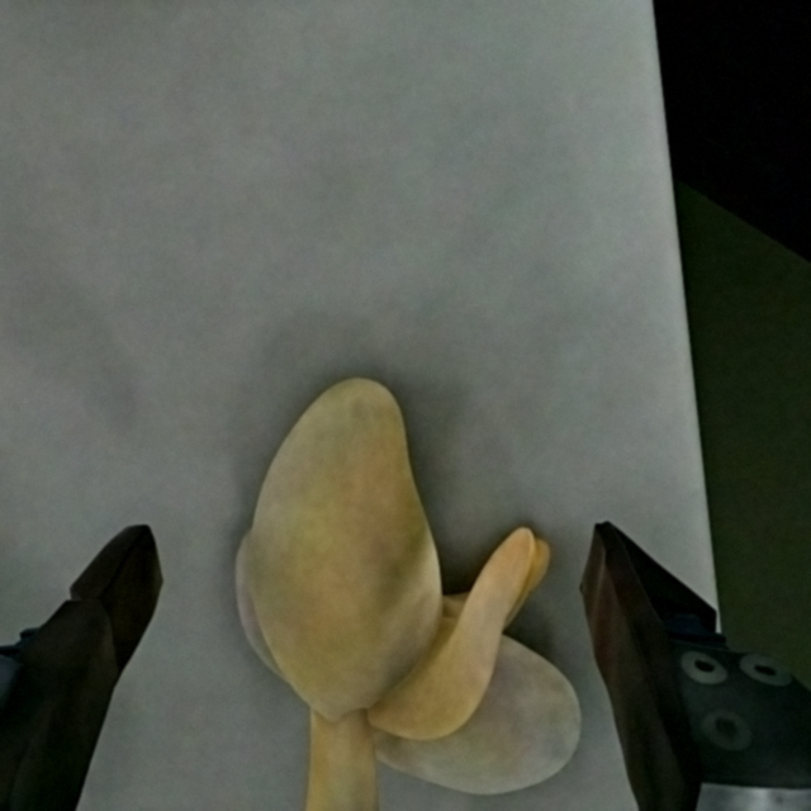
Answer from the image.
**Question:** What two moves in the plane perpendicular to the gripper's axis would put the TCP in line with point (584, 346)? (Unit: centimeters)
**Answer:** 4.7 centimeters to the right, 3.2 centimeters up

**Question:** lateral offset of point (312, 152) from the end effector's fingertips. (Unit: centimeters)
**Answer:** 1.2 centimeters to the left

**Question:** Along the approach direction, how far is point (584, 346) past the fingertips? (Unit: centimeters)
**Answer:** ~2.2 centimeters

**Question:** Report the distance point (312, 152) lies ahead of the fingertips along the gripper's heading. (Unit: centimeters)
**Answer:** ~2.2 centimeters

